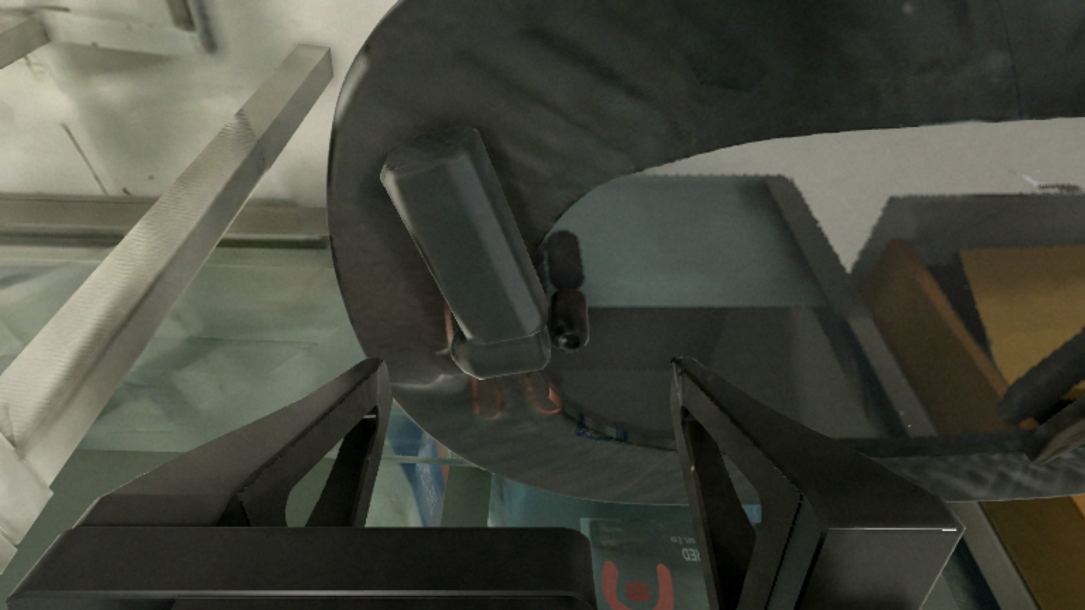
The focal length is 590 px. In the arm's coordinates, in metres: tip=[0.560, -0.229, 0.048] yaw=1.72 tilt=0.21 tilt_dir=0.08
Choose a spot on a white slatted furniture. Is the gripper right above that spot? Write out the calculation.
White slatted furniture: pixel (146, 278)
Spot straight below the gripper: (540, 129)
Gap right in the picture ≈ -0.237 m
Gap up in the picture ≈ -0.114 m
Picture right, in the arm's axes = (cos(yaw), sin(yaw)) = (cos(1.72), sin(1.72)) = (-0.149, 0.989)
Picture up, in the arm's axes = (-sin(yaw), cos(yaw)) = (-0.989, -0.149)
Move = gap right * picture right + gap up * picture up = -0.237 * (-0.149, 0.989) + (-0.114) * (-0.989, -0.149) = (0.148, -0.217) m
Target = tip + move = (0.560, -0.229) + (0.148, -0.217) = (0.708, -0.446) m
Distance to move = sqrt(0.148^2 + (-0.217)^2) = 0.263 m
Lined up (within 0.02 m)? 0.263 >= 0.02, so no
